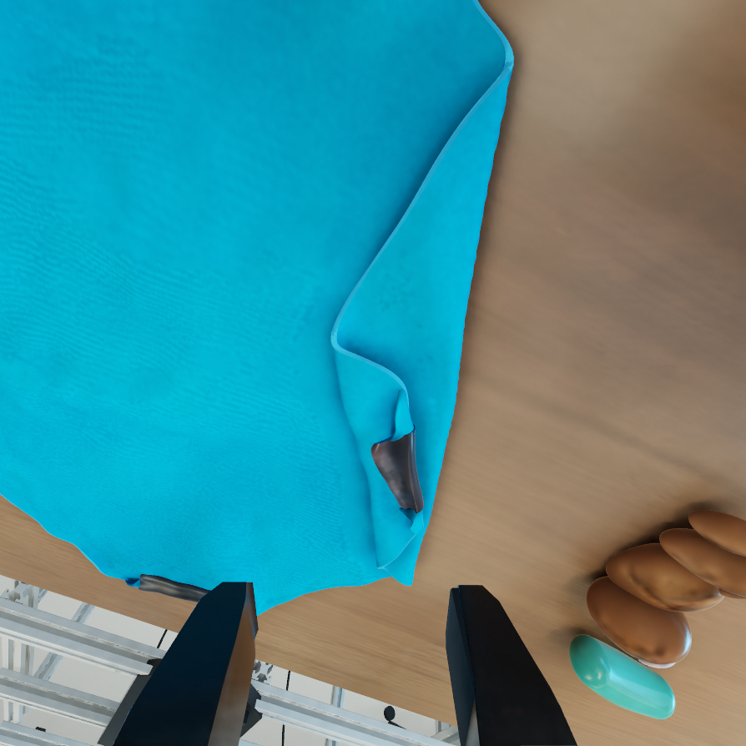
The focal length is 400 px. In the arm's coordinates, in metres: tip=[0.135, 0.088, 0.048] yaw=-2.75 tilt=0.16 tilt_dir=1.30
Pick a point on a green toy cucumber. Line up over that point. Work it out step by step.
Green toy cucumber: at (637, 694)
Where the gripper would land: (369, 457)
Gap right in the image ≈ 0.146 m
Gap up in the image ≈ -0.151 m
Image right, in the arm's axes = (cos(yaw), sin(yaw)) = (cos(-2.75), sin(-2.75)) = (-0.924, -0.382)
Image up, in the arm's axes = (-sin(yaw), cos(yaw)) = (0.382, -0.924)
Move = gap right × image right + gap up × image up = 0.146 × (-0.924, -0.382) + (-0.151) × (0.382, -0.924) = (-0.193, 0.084) m
Target = tip + move = (0.135, 0.088) + (-0.193, 0.084) = (-0.058, 0.172) m
Distance to move = √((-0.193)² + 0.084²) = 0.210 m
Lined up before moving (within 0.02 m)? 0.210 ≥ 0.02, so no
